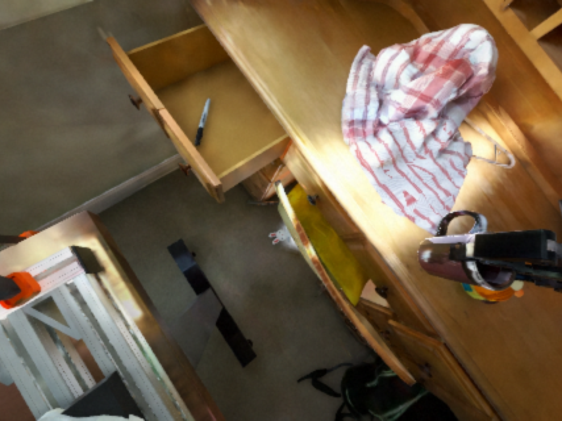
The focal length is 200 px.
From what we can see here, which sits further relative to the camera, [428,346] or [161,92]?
[161,92]

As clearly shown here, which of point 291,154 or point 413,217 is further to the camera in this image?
point 291,154

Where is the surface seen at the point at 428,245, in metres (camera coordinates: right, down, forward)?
(0.228, 0.055, 0.319)

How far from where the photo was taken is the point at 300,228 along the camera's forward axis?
30.5cm

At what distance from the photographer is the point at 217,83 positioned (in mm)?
552

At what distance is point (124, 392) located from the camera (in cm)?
24.5

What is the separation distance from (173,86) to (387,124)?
0.524 m

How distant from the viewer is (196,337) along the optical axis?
0.531 meters

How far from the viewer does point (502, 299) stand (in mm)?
369

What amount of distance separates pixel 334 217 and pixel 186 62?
0.523m

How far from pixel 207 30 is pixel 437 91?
0.493m

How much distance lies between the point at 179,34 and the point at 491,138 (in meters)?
0.760

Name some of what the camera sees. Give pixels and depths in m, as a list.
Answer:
- red white cloth [429,171]: 0.421 m
- dark mug [440,246]: 0.298 m
- wooden chair [325,275]: 0.303 m
- desk drawer [191,66]: 0.517 m

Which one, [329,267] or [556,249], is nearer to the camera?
[556,249]

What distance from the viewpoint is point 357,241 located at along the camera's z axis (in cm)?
47.0

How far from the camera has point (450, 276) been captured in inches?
11.35

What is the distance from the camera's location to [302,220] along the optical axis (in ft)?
2.069

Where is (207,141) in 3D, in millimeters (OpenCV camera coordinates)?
(-188, -175, 517)
